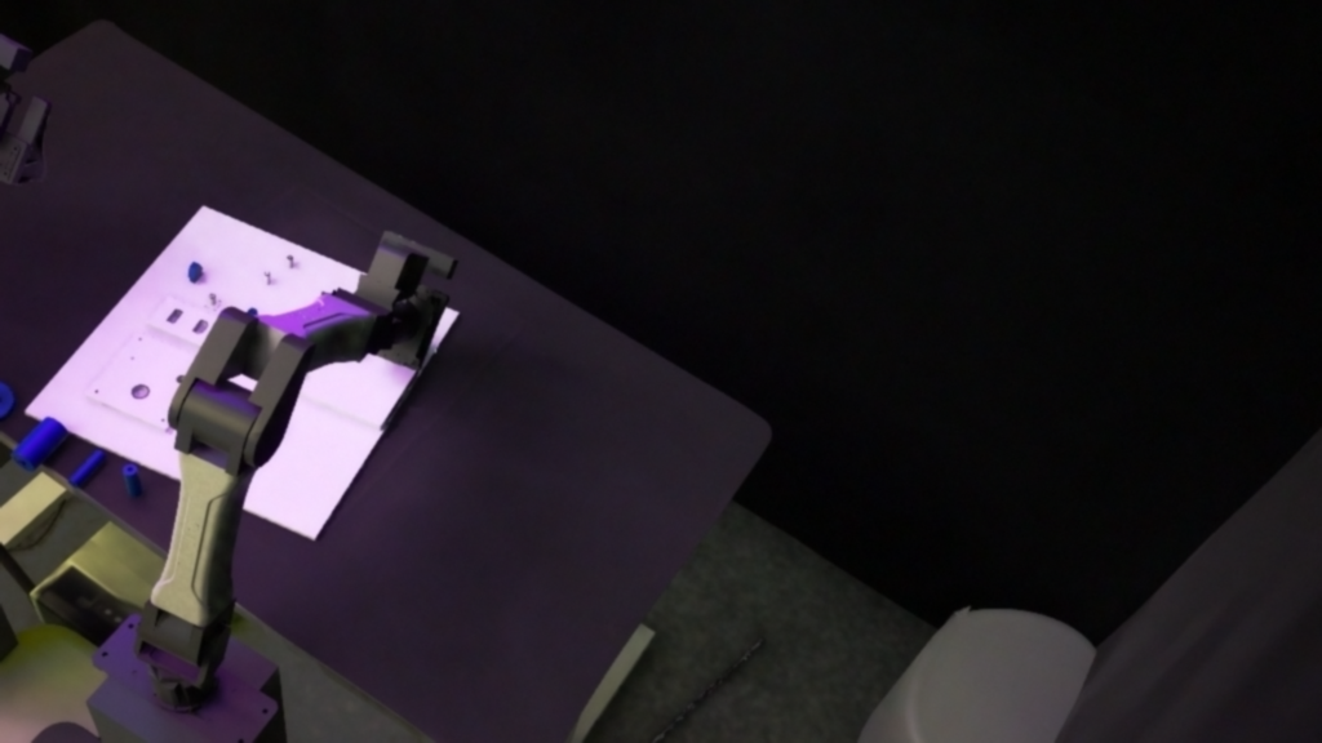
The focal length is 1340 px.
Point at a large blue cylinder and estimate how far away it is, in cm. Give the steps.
Pixel: (35, 452)
Edges: (19, 465), (60, 422)
Size in pixels = sqrt((60 - 19)**2 + (465 - 422)**2) = 59 px
Physical size ~ 6.5 cm
Depth = focal length * physical size / size in pixels = 1340 * 6.5 / 59 = 147.6 cm
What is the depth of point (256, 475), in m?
1.597
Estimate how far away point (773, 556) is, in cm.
256.9
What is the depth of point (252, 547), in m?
1.548
